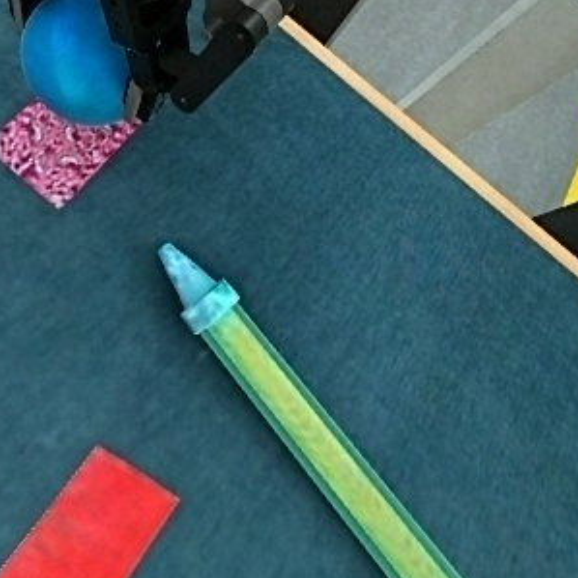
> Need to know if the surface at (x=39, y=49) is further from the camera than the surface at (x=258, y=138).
No
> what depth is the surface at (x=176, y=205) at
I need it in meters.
About 0.278 m
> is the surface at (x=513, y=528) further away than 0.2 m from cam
Yes
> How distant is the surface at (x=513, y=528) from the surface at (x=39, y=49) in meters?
About 0.354 m
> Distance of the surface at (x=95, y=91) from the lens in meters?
About 0.180 m
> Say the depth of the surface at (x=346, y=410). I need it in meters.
About 0.302 m
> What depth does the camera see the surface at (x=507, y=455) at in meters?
About 0.342 m
